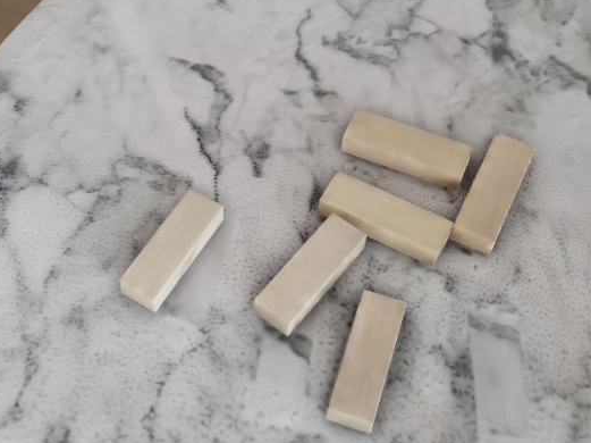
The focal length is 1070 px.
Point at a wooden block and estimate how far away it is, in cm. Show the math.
Location: (504, 186)
Opposite edges: (471, 183), (512, 201)
Apparent size = √((512 - 471)² + (201 - 183)²) = 45 px
Physical size ≈ 2.5 cm
Depth = focal length × physical size / apparent size = 1070 × 2.5 / 45 = 59.4 cm
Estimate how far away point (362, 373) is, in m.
0.575
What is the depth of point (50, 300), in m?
0.633
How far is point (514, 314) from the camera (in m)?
0.605
